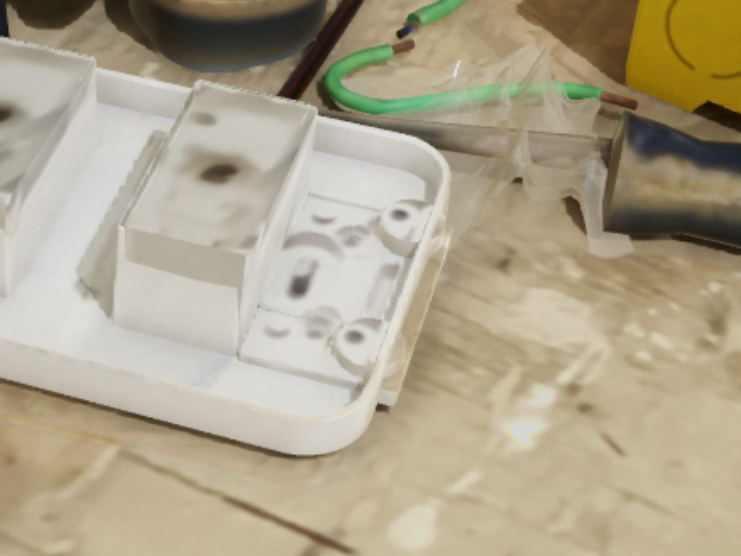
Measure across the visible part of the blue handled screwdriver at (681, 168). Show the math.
Physical size ~ 1.9 cm
Endpoints: (671, 232), (688, 133)
Apparent size = sqrt((688 - 671)**2 + (232 - 133)**2) = 100 px
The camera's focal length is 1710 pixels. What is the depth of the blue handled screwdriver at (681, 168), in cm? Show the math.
Distance = focal length * physical size / apparent size = 1710 * 1.9 / 100 = 32.5 cm
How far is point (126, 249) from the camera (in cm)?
30.0
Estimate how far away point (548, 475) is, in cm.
29.6
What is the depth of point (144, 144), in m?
0.346
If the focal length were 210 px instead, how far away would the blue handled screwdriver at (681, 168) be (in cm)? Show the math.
Distance = focal length * physical size / apparent size = 210 * 1.9 / 100 = 4.0 cm
